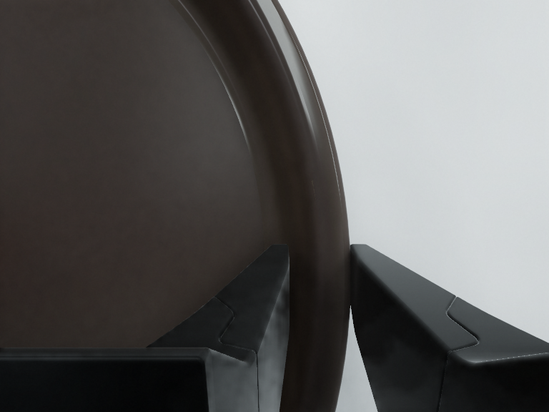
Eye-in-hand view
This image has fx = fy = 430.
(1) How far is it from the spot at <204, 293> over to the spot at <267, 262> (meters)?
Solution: Approximately 0.034 metres
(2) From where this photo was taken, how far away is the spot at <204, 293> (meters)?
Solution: Approximately 0.117 metres
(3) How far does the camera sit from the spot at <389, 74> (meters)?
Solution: Approximately 0.170 metres
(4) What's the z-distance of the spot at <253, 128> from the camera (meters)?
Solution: Approximately 0.119 metres
